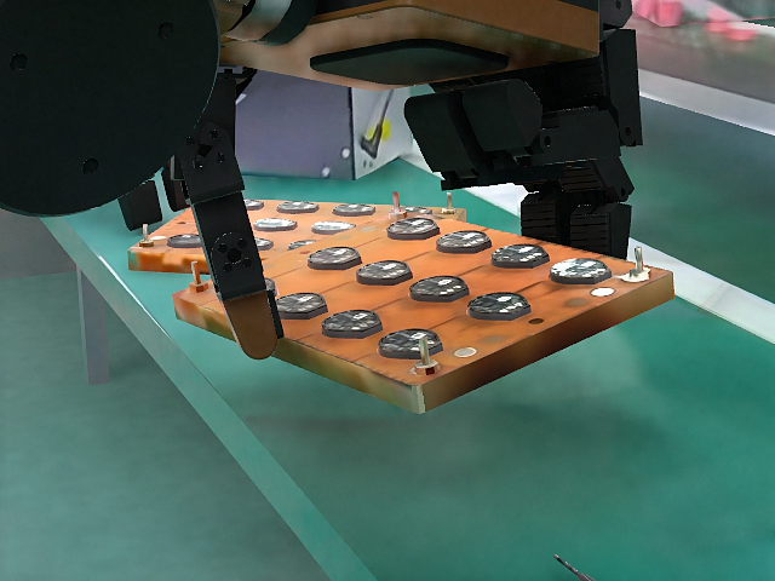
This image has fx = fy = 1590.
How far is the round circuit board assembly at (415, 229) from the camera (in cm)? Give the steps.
True span ≈ 2.8 cm
Edges: (386, 229), (439, 229)
Apparent span = 439 − 386 = 53 px
Depth = focal length × true span ÷ apparent span = 1590 × 2.8 ÷ 53 = 84.0 cm
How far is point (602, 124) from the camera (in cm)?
64.2
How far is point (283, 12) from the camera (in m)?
0.57
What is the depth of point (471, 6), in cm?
57.2
